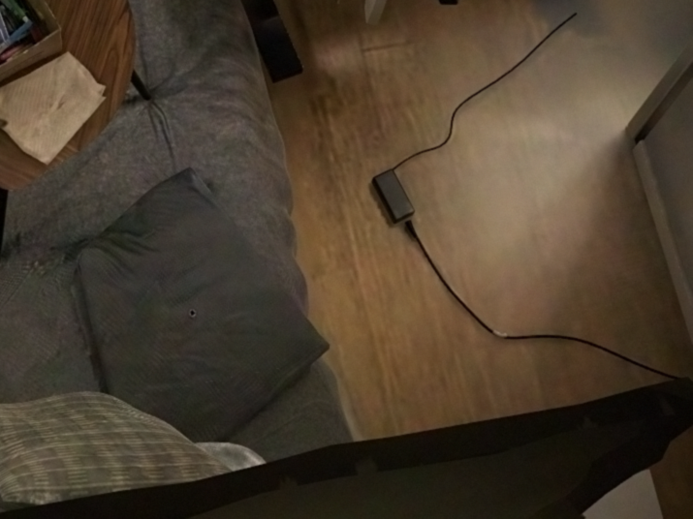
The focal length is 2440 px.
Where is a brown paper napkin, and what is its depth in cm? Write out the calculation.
Location: (24, 108)
Endpoints: (8, 134), (76, 59)
Size in pixels = sqrt((76 - 8)^2 + (134 - 59)^2) = 101 px
True size: about 18.9 cm
Depth = focal length * true size / size in pixels = 2440 * 18.9 / 101 = 456.6 cm
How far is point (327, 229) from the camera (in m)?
5.361
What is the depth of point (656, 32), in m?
5.577
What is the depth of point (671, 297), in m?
5.382
